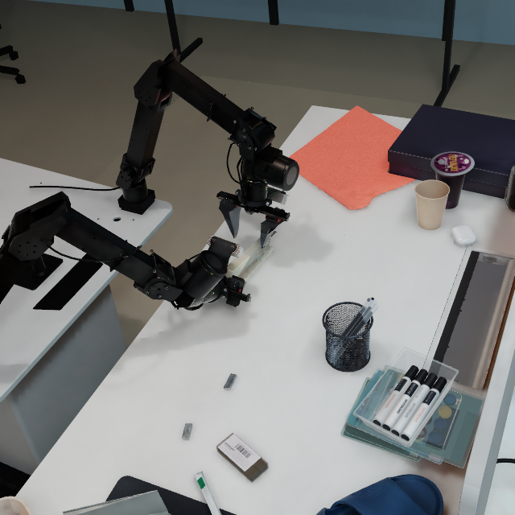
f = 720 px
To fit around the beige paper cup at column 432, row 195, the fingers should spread 0.06 m.
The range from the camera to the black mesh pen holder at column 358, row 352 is 1.31 m.
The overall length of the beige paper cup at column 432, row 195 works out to 0.11 m.
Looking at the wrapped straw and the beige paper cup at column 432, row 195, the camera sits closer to the wrapped straw.
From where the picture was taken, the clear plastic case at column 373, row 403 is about 1.19 m away.
